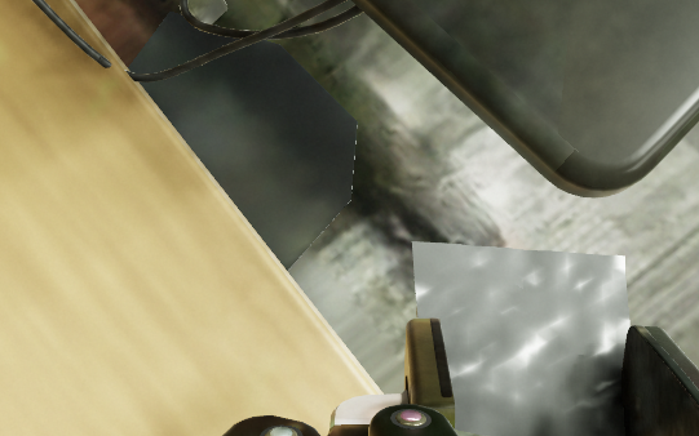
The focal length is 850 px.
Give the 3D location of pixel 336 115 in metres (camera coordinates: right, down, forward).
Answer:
(-0.016, -0.124, 1.026)

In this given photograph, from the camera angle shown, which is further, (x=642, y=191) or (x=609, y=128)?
(x=642, y=191)

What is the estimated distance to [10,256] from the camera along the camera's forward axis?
0.308m

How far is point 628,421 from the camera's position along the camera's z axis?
162 millimetres

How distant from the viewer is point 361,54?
1039 mm

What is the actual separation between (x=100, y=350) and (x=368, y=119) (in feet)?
2.470

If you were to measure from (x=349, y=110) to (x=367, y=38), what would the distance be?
0.306 feet

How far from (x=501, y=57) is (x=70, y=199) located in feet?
0.556

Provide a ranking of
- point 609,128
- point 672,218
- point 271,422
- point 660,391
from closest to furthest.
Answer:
point 271,422 < point 660,391 < point 609,128 < point 672,218

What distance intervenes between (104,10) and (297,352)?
0.874 meters

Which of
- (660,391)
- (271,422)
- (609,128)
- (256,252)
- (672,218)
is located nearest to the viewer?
(271,422)

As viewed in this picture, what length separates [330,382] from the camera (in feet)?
0.971

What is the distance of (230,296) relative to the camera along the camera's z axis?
30.2 cm

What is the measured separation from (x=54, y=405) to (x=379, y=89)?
0.778 metres

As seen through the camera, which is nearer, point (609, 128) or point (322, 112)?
point (609, 128)

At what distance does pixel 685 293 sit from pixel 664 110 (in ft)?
2.712

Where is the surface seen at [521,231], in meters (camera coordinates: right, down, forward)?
(0.202, 0.016, 0.999)

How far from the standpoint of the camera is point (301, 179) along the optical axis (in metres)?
1.017

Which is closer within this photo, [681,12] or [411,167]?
[681,12]

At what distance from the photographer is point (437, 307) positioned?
0.173 meters

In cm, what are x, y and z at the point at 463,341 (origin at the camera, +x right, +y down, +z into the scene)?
(2.3, 2.5, 17.1)

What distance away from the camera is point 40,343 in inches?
11.93

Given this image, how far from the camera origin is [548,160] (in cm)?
22.2
